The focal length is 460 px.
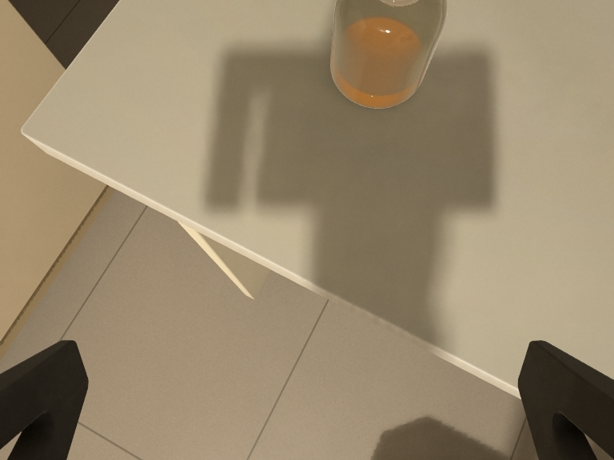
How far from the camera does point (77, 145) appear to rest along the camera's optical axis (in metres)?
0.26

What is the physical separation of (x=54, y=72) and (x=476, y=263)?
2.311ft

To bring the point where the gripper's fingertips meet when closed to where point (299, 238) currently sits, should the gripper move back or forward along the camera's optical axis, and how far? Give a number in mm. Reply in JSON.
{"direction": "forward", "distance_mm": 143}

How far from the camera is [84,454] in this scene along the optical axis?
0.90 m

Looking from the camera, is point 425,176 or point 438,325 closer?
point 438,325

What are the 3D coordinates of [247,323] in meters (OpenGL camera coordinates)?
(-0.123, -0.194, -0.963)

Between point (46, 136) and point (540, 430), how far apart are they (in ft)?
0.90

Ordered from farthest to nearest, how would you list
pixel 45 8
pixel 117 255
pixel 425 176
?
pixel 45 8 > pixel 117 255 > pixel 425 176

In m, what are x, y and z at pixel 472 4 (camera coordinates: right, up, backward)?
(0.102, 0.140, -0.288)

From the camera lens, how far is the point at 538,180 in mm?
257

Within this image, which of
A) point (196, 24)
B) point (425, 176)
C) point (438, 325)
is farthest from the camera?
point (196, 24)

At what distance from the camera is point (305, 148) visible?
0.858 feet

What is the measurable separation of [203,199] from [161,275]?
78.6cm

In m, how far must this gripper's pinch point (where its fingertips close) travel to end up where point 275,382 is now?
0.87

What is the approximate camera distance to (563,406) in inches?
3.48

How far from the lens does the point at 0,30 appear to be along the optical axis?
590 millimetres

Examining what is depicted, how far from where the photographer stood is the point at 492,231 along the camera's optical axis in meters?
0.25

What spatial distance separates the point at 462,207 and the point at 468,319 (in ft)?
0.20

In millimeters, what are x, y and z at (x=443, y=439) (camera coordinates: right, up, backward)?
(265, -408, -904)

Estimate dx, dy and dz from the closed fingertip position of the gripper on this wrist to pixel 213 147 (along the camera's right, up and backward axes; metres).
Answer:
(-0.052, 0.076, -0.157)

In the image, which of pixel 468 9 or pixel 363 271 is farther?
pixel 468 9

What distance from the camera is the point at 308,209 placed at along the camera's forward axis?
252 millimetres

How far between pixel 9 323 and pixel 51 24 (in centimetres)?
74.6

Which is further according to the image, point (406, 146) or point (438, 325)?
point (406, 146)

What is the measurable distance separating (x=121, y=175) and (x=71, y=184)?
0.69 m

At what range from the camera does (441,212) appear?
25.2cm

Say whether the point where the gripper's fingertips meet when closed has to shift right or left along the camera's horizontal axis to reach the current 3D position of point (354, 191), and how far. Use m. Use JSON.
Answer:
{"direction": "right", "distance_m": 0.027}
